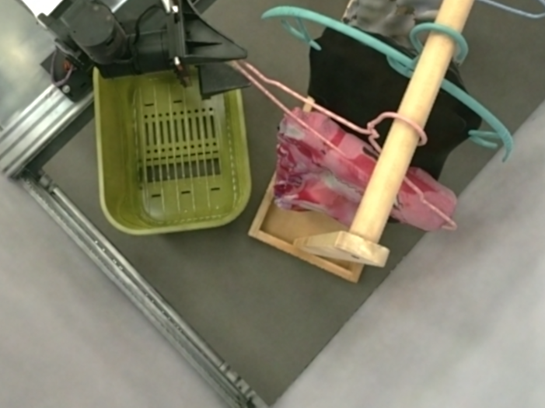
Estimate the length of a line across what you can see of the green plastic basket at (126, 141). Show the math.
Physical size ≈ 28.0 cm
Opposite edges: (97, 152), (247, 144)
Size in pixels = √((247 − 97)² + (152 − 144)²) = 150 px
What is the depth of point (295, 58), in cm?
107.1
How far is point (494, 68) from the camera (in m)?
1.049
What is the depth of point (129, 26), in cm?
109.3
